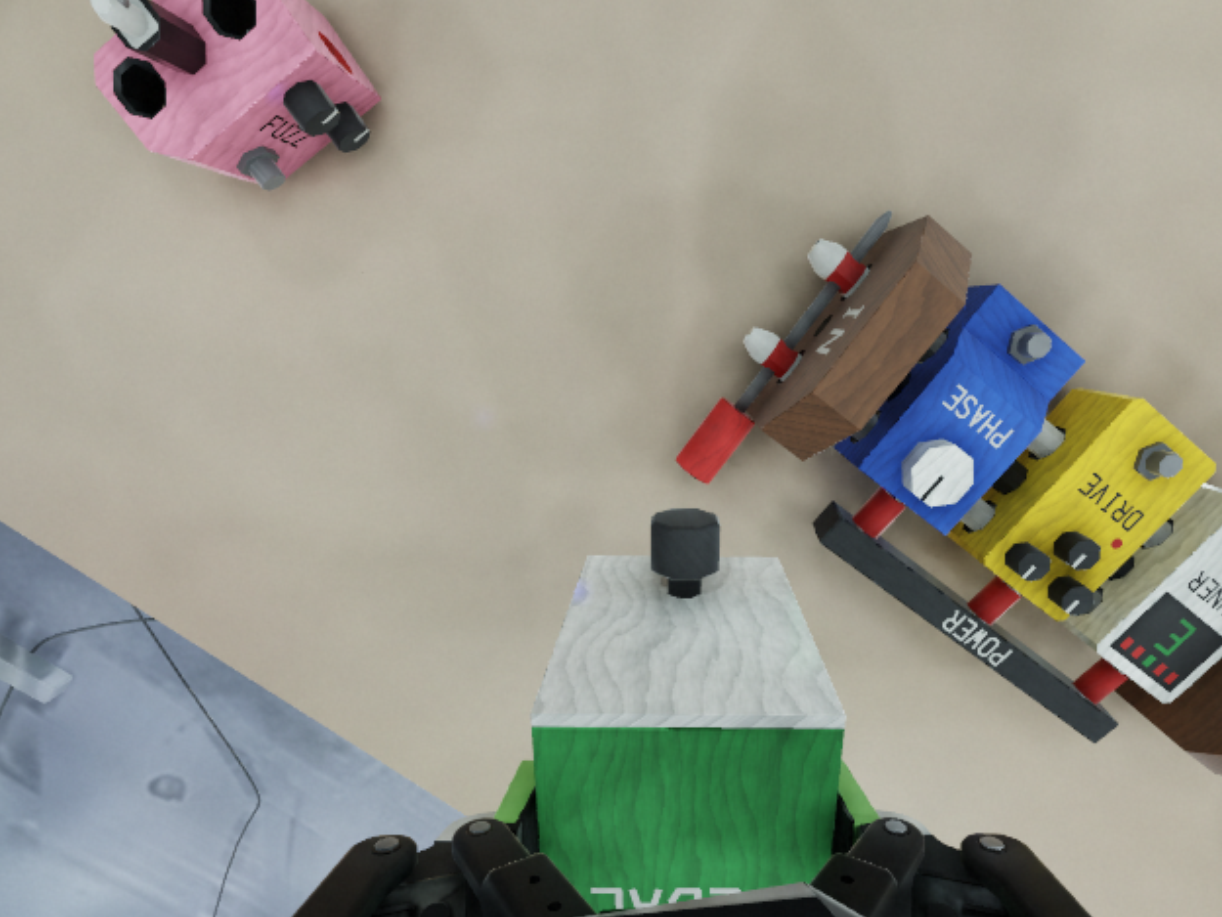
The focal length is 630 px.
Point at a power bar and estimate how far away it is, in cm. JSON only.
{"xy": [1017, 665], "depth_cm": 30.8}
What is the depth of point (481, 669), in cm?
36.8
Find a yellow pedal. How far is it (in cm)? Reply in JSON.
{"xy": [1062, 546], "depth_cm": 28.2}
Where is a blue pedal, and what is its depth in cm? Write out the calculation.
Position in the image: (982, 433)
Endpoints: (899, 498), (1045, 325)
Span in the image = √((1045 − 899)² + (498 − 325)²) = 226 px
True span ≈ 9.5 cm
Depth = focal length × true span ÷ span in the image = 630 × 9.5 ÷ 226 = 26.5 cm
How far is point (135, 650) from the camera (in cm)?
133.0
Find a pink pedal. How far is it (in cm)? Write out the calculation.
Position in the image: (235, 88)
Endpoints: (135, 134), (314, 9)
Span in the image = √((314 − 135)² + (134 − 9)²) = 218 px
True span ≈ 8.5 cm
Depth = focal length × true span ÷ span in the image = 630 × 8.5 ÷ 218 = 24.6 cm
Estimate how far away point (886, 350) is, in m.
0.227
